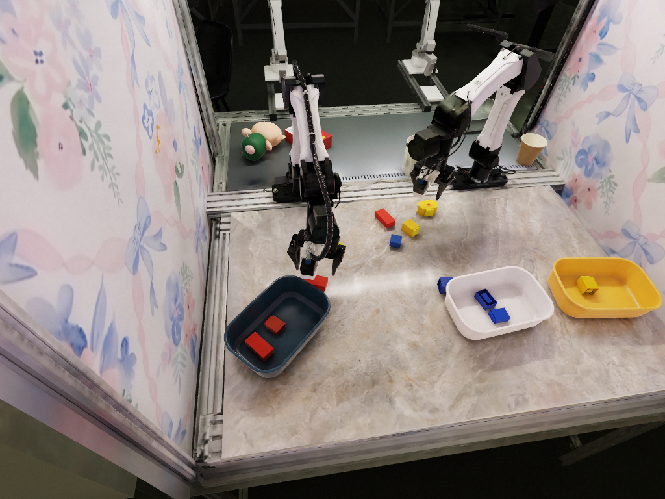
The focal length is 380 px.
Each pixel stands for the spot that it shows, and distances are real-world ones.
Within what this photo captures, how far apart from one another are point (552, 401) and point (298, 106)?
0.860 m

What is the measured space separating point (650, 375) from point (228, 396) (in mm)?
968

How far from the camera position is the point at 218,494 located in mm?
900

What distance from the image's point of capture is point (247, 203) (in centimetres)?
122.1

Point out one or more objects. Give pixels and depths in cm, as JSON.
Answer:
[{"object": "white container", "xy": [524, 306], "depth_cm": 98.8}, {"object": "yellow container", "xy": [627, 279], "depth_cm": 103.6}, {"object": "large red toy brick", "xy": [263, 354], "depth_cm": 85.6}, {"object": "dark blue container", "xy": [296, 297], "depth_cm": 98.6}, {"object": "plush toy", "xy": [267, 136], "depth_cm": 134.5}, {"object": "paper cup", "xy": [531, 144], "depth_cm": 138.6}]

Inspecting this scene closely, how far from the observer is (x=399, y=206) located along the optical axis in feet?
4.041

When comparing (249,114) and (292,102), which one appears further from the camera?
(249,114)

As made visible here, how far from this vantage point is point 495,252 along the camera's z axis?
3.650 feet

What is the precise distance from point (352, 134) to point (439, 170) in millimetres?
550

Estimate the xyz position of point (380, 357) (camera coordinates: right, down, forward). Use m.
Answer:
(0.114, 0.254, 0.888)

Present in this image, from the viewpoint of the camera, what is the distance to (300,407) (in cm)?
80.8

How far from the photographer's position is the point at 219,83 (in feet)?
6.866

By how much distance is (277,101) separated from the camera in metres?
1.594

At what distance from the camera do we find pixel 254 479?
2.629 ft

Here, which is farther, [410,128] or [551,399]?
[410,128]

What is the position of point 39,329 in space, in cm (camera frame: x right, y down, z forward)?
(-25.6, 7.0, 32.9)

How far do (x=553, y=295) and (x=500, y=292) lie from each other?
139 mm

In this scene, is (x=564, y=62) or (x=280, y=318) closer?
(x=280, y=318)
